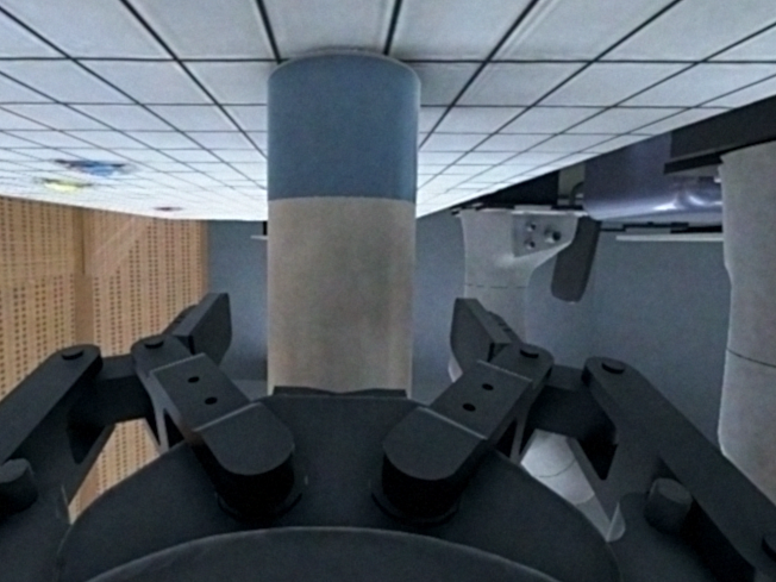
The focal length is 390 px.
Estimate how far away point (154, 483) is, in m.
0.066
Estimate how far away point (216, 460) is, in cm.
6.1
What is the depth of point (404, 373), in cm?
15.9
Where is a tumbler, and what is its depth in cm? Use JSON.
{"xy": [313, 135], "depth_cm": 13.9}
